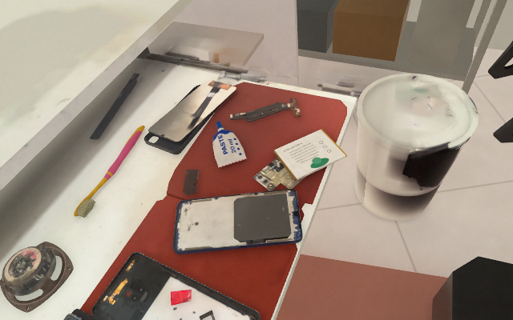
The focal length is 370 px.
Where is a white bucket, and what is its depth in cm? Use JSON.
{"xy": [431, 113], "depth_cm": 109.3}
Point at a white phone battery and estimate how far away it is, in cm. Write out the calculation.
Location: (313, 147)
Opposite edges: (283, 166), (334, 142)
Apparent span = √((334 − 283)² + (166 − 142)²) = 56 px
True span ≈ 8.5 cm
Depth = focal length × true span / apparent span = 370 × 8.5 / 56 = 56.2 cm
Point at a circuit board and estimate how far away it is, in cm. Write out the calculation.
Location: (272, 179)
Opposite edges: (268, 190), (286, 168)
Apparent span = √((286 − 268)² + (190 − 168)²) = 28 px
True span ≈ 4.1 cm
Depth = focal length × true span / apparent span = 370 × 4.1 / 28 = 54.2 cm
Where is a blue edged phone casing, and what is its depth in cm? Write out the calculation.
Location: (245, 218)
Opposite edges: (174, 227), (299, 215)
Apparent span = √((299 − 174)² + (227 − 215)²) = 126 px
True span ≈ 16.1 cm
Depth = focal length × true span / apparent span = 370 × 16.1 / 126 = 47.3 cm
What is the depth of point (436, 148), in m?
0.993
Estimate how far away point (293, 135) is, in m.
0.564
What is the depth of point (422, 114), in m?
1.093
